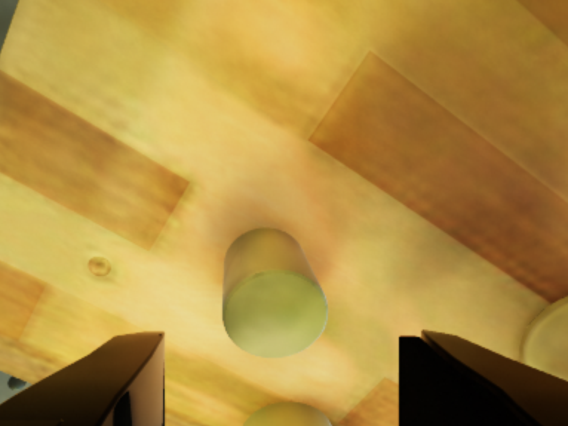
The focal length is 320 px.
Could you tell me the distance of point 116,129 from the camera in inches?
3.50

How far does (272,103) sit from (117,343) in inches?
2.95

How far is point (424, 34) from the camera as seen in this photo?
0.319 ft

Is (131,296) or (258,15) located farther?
(131,296)

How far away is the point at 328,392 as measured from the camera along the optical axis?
13.7 centimetres

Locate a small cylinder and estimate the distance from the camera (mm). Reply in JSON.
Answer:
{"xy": [266, 303], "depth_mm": 83}

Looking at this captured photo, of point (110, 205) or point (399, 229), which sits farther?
point (399, 229)

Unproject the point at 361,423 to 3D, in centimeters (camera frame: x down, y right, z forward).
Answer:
(9.2, 3.1, 14.6)

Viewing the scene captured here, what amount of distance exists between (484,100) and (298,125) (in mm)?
55

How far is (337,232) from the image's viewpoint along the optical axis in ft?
0.370

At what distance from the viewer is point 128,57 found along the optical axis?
84mm

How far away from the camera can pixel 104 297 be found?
106mm

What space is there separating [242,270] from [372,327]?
6.9 cm

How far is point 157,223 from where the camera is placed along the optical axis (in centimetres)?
10.1

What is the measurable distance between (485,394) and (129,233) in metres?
0.097

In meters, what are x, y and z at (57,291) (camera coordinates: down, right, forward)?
(0.029, -0.083, 0.102)

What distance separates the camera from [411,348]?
0.071 m

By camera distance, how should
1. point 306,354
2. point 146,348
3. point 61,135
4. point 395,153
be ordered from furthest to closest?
point 306,354 > point 395,153 > point 61,135 > point 146,348
